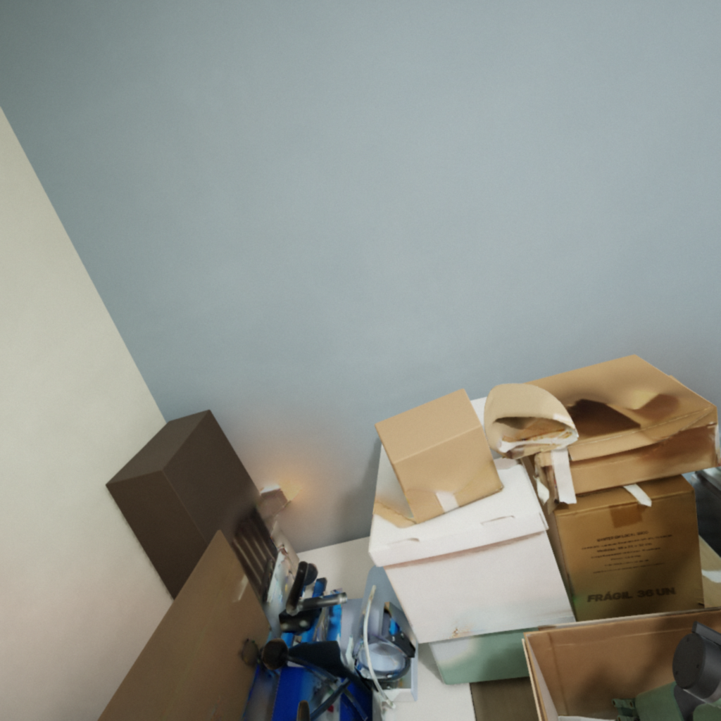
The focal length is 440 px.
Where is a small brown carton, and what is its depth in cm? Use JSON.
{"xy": [452, 442], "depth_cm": 68.8}
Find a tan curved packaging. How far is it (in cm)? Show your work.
Location: (527, 422)
Opposite edges: (484, 428), (564, 406)
Size in the image = √((564 − 484)² + (428 − 406)²) = 83 px
Real size ≈ 13.0 cm
Distance = focal length × real size ÷ size in the image = 440 × 13.0 ÷ 83 = 68.9 cm
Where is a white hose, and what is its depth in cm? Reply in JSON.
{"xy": [365, 618], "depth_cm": 82.9}
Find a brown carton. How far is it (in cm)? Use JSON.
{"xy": [618, 415], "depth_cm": 73.9}
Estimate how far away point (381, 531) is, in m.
0.742
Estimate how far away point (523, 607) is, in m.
0.731
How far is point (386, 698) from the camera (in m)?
0.811
